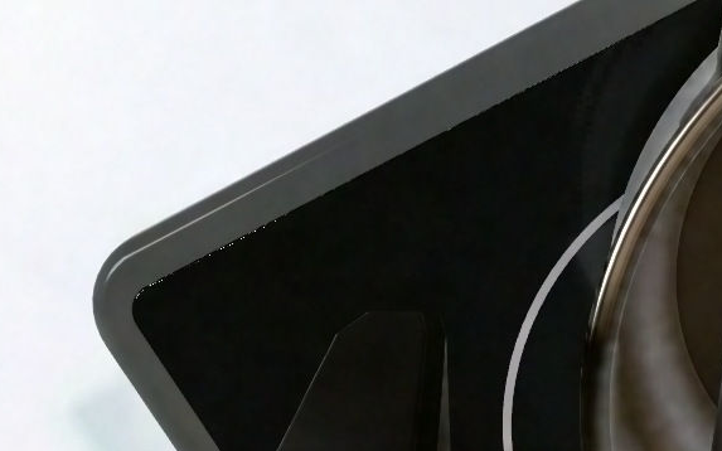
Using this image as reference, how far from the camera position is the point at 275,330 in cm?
20.3

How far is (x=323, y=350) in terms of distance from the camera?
0.666 feet

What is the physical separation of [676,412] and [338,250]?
0.063m

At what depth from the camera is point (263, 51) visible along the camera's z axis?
19.4 centimetres

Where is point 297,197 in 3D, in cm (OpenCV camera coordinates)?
(-1.0, -0.5, 19.6)

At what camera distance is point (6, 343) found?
0.706ft

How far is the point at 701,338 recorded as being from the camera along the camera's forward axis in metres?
0.192

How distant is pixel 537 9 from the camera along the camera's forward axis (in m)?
0.185

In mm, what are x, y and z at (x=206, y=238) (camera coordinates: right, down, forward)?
(-25, 2, 200)

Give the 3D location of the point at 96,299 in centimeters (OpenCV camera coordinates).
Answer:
(-4.4, 1.2, 20.6)

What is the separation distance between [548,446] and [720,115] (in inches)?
3.47

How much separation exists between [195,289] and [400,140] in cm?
4.3

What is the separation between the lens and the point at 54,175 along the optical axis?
0.205 meters

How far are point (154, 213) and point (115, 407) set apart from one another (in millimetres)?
37

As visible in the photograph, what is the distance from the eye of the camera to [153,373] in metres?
0.208

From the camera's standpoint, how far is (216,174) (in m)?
0.201

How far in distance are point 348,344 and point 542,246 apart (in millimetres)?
75
